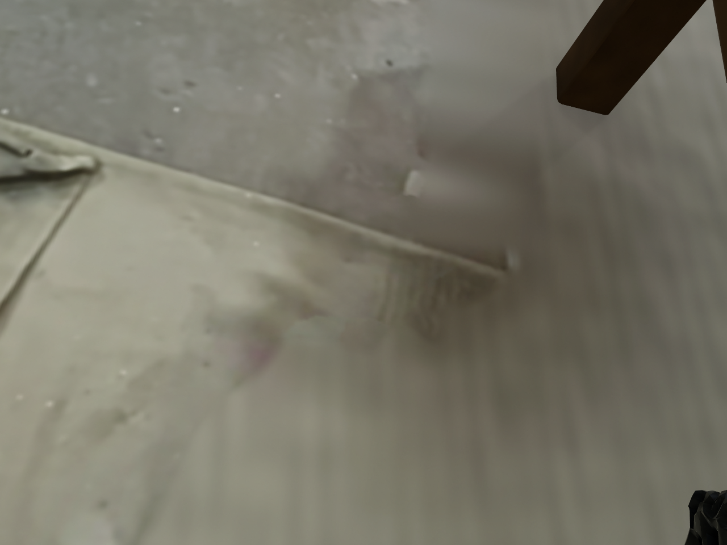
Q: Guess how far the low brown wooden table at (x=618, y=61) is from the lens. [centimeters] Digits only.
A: 49.3
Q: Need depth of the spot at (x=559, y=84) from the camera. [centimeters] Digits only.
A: 53.5
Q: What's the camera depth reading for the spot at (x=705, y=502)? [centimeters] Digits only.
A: 8.8
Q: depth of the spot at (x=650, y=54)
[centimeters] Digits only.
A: 48.5
